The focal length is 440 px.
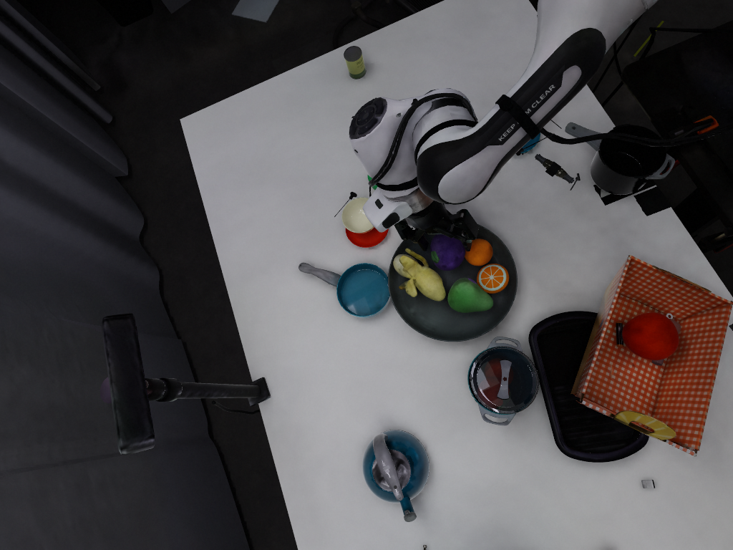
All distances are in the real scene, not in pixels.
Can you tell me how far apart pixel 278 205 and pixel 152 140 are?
1464 mm

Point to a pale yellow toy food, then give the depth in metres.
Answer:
(414,271), 0.858 metres

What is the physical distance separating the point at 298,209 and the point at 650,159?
73.0 cm

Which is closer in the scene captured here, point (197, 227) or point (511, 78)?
point (511, 78)

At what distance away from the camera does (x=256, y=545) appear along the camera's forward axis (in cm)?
153.8

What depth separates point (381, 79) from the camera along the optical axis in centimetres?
107.1

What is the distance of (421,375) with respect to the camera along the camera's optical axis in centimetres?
86.1

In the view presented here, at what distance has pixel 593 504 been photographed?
0.753 m

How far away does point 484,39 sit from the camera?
1.053 meters

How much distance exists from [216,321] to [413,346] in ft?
3.812

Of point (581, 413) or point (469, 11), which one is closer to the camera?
point (581, 413)

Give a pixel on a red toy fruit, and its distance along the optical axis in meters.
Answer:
(656, 334), 0.707 meters

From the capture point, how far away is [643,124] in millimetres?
1725

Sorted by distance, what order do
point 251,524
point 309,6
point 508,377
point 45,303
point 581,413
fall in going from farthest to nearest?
1. point 309,6
2. point 251,524
3. point 45,303
4. point 581,413
5. point 508,377

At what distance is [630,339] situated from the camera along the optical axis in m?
0.734

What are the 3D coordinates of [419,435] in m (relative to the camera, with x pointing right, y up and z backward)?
(0.100, -0.301, -0.831)

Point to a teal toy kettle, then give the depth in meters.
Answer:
(413, 453), 0.768 meters

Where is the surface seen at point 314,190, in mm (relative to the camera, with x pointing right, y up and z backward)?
(-119, 194, -1016)

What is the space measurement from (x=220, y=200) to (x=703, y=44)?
109.6 cm

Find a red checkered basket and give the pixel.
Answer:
(687, 381)

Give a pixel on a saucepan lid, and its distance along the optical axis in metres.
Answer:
(499, 377), 0.750 metres

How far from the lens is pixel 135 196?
204.7 centimetres

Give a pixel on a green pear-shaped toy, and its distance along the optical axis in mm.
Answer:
[462, 297], 824 mm
